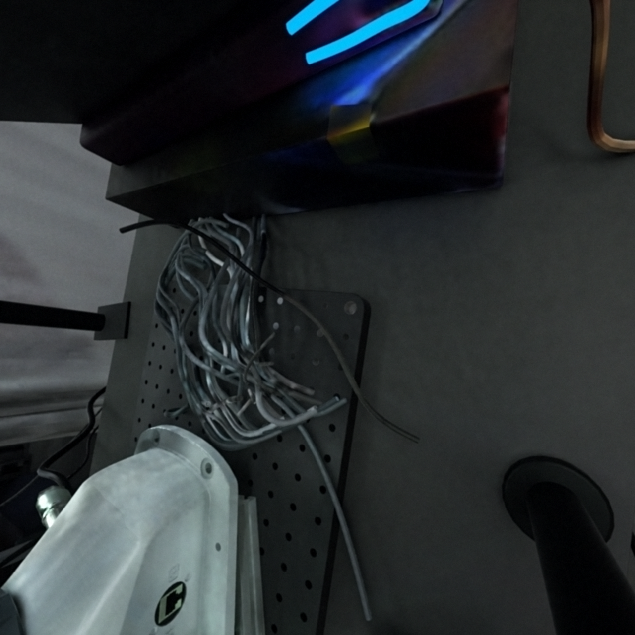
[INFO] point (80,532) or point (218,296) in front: Point (80,532).
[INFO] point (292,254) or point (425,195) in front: Point (425,195).
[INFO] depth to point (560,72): 0.20 meters.
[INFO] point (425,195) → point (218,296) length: 0.24 meters.
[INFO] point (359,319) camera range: 0.24 meters.
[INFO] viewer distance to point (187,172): 0.26 meters.
